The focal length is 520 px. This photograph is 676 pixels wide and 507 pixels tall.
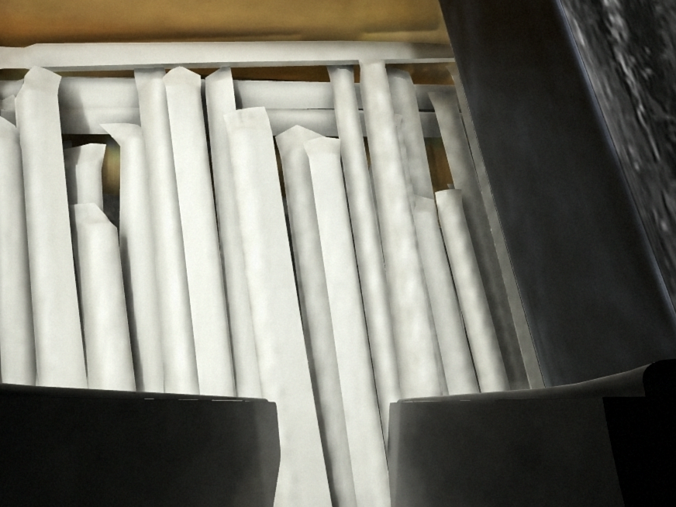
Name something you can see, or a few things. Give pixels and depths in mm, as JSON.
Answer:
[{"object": "wrapped straw", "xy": [286, 341], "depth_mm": 187}]

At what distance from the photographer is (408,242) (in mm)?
213

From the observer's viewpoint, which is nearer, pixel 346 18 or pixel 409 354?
pixel 409 354

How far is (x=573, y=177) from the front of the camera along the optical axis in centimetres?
11.3

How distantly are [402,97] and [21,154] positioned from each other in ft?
0.552

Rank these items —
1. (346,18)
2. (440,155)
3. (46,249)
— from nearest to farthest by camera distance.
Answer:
(46,249)
(346,18)
(440,155)

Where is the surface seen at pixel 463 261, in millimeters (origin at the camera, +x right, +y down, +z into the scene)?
(51, 3, 214)

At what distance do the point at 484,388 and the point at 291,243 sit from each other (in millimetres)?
103

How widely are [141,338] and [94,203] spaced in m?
0.054

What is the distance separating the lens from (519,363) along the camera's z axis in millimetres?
205

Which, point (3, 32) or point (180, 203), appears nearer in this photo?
point (180, 203)

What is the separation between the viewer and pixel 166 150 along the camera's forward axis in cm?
21.4

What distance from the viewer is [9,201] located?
182mm

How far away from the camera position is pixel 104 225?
191mm

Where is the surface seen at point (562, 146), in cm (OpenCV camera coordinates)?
(5.0, -2.4, 11.6)

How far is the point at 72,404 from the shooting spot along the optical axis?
0.025m

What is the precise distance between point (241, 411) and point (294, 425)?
129 mm

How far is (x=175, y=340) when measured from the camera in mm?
188
